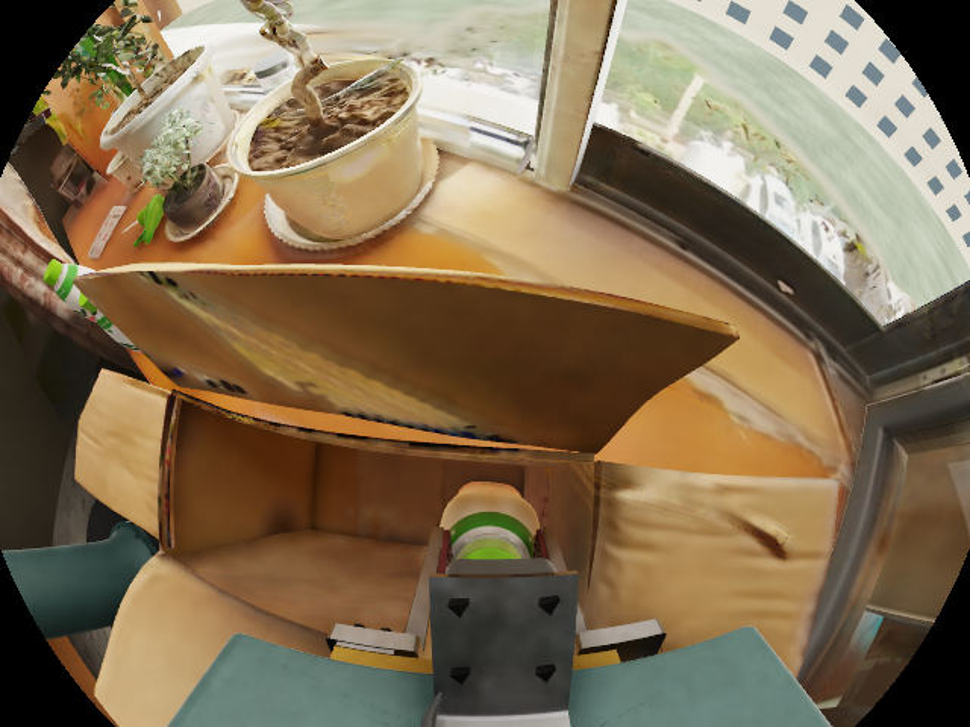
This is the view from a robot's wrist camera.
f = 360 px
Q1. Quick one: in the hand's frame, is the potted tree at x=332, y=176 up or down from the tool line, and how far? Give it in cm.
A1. 22.2 centimetres up

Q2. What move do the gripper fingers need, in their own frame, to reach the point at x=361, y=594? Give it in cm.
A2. 7.2 centimetres left, then 5.0 centimetres down, then 0.8 centimetres forward

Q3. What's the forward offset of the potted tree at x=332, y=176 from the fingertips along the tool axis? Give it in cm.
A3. approx. 16.2 centimetres

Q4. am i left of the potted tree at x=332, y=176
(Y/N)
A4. N

